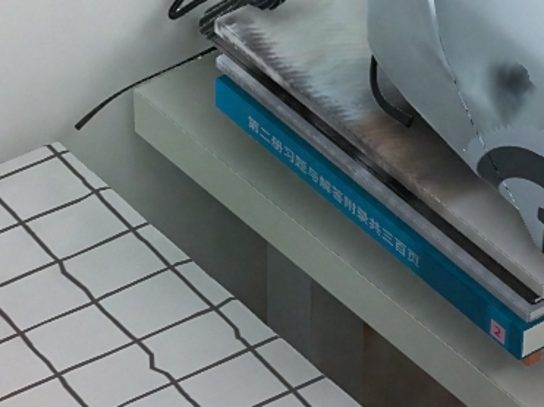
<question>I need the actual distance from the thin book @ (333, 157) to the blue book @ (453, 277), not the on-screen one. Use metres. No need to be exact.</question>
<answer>0.1 m</answer>
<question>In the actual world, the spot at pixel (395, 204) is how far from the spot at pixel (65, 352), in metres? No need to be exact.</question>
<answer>0.2 m</answer>
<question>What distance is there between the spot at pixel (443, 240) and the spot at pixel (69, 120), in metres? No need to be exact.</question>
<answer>0.3 m</answer>
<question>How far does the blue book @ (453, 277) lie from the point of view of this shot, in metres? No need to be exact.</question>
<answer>1.7 m</answer>
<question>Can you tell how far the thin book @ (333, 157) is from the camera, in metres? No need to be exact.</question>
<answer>1.7 m</answer>
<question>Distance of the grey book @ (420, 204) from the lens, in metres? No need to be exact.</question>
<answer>1.7 m</answer>
